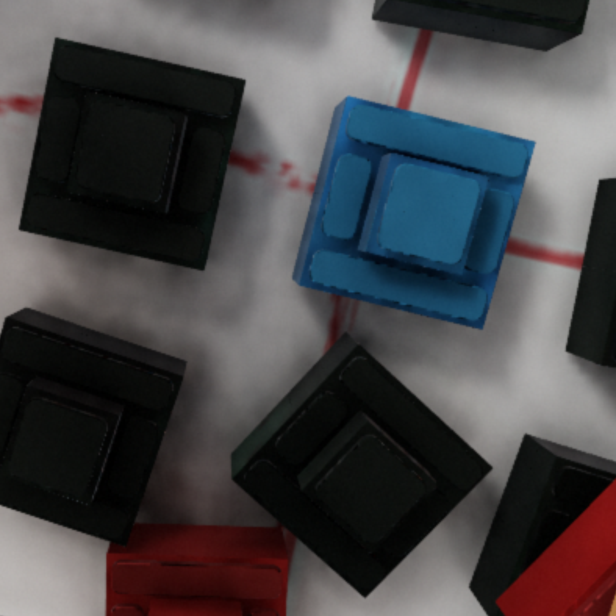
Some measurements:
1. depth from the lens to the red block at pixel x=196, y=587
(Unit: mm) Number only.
183
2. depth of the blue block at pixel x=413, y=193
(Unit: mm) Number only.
171
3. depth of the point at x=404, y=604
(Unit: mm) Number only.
209
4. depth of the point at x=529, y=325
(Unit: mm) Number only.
206
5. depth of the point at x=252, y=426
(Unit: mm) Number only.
204
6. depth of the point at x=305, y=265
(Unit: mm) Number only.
182
